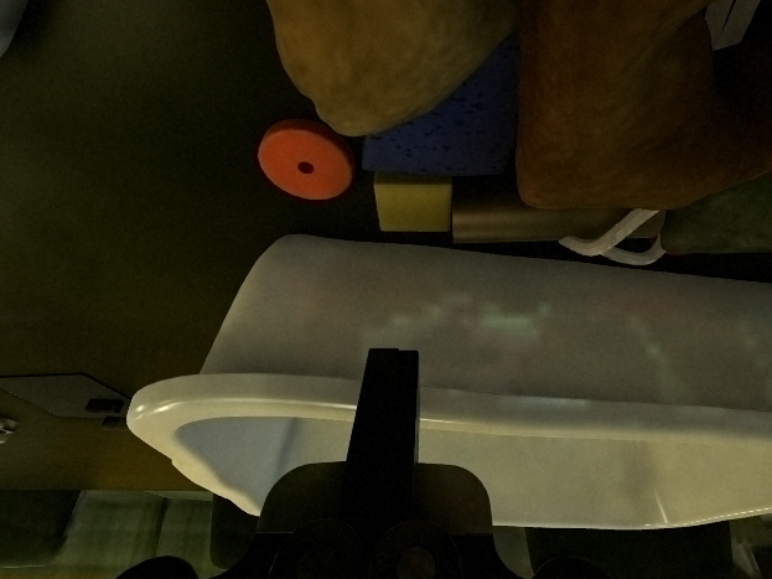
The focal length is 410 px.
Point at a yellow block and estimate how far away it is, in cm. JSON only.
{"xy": [434, 208], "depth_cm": 18.2}
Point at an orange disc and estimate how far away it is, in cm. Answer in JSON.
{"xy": [309, 145], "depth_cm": 16.7}
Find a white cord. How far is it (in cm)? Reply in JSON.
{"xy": [590, 244], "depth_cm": 17.2}
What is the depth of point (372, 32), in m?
0.07
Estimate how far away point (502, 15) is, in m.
0.08
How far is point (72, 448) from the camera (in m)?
0.60
